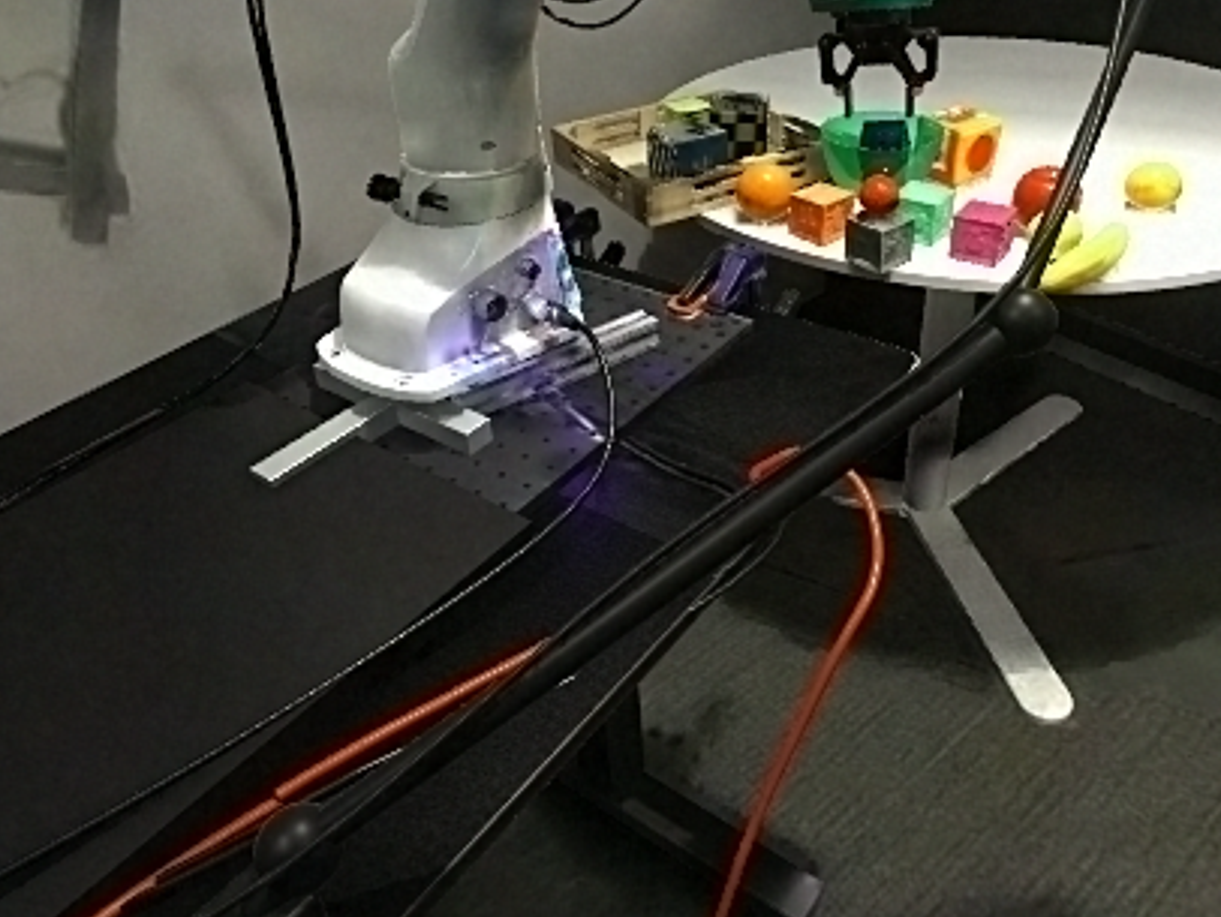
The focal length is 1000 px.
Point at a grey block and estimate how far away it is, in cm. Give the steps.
Location: (885, 239)
Edge pixels: (845, 243), (914, 243)
Apparent size = 914 − 845 = 69 px
True size ≈ 7.6 cm
Distance from the camera = focal length × true size ÷ apparent size = 1000 × 7.6 ÷ 69 = 110.1 cm
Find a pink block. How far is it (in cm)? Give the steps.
Location: (984, 239)
Edge pixels: (950, 228), (1013, 238)
Apparent size = √((1013 − 950)² + (238 − 228)²) = 64 px
True size ≈ 6.9 cm
Distance from the camera = focal length × true size ÷ apparent size = 1000 × 6.9 ÷ 64 = 107.8 cm
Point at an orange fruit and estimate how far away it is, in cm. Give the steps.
Location: (759, 187)
Edge pixels: (743, 213), (784, 171)
Apparent size = √((784 − 743)² + (213 − 171)²) = 59 px
True size ≈ 6.9 cm
Distance from the camera = focal length × true size ÷ apparent size = 1000 × 6.9 ÷ 59 = 116.9 cm
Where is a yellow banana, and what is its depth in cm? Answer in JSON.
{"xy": [1087, 260], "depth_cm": 104.3}
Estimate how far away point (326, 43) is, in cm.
150.3
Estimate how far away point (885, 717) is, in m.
1.499
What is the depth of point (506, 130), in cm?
74.9
